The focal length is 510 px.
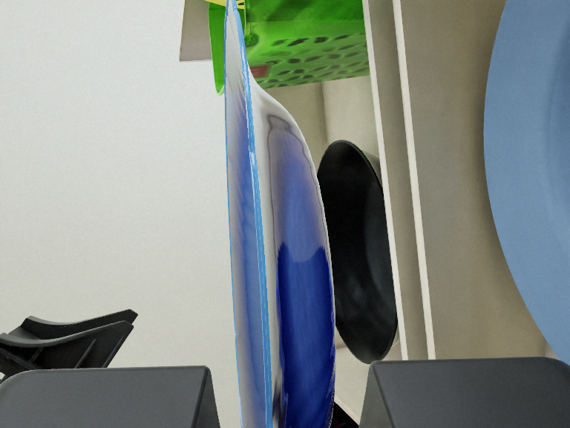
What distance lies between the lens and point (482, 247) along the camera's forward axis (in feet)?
1.002

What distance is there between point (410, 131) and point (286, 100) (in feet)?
1.193

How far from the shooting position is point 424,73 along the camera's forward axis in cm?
29.4

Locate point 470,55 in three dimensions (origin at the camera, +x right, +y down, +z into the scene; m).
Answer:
(0.109, -0.093, 0.301)

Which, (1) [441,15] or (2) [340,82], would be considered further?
(2) [340,82]

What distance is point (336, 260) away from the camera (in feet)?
1.849

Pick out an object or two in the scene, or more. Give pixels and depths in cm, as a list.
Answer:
- blue plate [272, 206]: 14.2 cm

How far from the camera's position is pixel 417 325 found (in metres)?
0.331

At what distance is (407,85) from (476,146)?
55 mm

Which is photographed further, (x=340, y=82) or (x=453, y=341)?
(x=340, y=82)

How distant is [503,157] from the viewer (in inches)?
10.98

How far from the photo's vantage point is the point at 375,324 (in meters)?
0.510

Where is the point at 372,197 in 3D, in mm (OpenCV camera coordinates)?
(89, -17, 522)

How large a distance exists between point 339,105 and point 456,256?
1.091ft

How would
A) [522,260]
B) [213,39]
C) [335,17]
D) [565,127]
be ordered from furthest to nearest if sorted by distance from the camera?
1. [213,39]
2. [335,17]
3. [522,260]
4. [565,127]

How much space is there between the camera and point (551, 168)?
25.5cm

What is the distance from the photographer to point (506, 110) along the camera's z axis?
0.273 m

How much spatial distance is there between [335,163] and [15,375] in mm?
475
